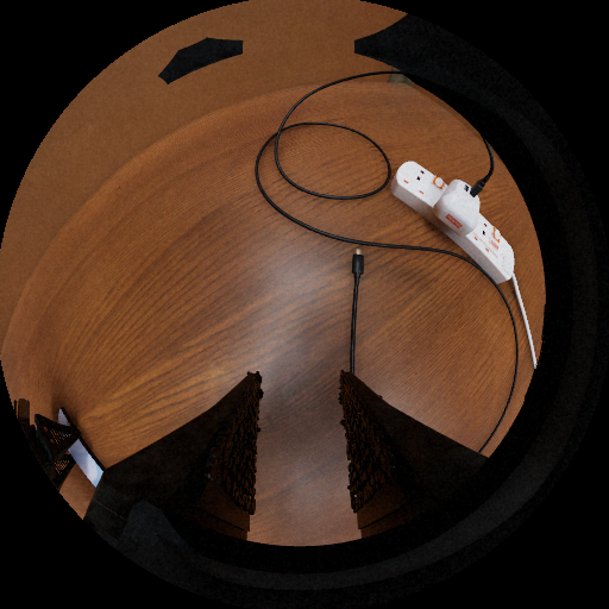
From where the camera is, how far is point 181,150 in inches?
9.18

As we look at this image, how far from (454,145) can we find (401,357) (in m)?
0.42

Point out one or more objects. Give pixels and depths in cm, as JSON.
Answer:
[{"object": "white charger plug", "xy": [459, 220], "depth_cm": 16.6}]

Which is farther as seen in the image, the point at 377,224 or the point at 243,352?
the point at 377,224

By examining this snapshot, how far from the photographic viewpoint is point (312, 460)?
165 millimetres

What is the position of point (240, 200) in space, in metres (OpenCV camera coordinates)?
(-0.072, -0.117, 0.213)

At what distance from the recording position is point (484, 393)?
0.18 metres

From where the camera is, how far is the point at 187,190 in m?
0.22

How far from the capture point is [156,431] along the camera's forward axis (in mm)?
163

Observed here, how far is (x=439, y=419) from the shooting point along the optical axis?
6.83 inches

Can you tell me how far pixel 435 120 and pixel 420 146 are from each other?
172 mm

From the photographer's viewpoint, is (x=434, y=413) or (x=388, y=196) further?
(x=388, y=196)

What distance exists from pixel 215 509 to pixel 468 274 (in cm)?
29.4

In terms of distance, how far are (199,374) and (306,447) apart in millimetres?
122

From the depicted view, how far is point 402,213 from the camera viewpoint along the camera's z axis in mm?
216

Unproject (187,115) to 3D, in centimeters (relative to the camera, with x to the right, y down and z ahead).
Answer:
(-21.3, -34.3, 23.6)

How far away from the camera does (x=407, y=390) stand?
18.0cm
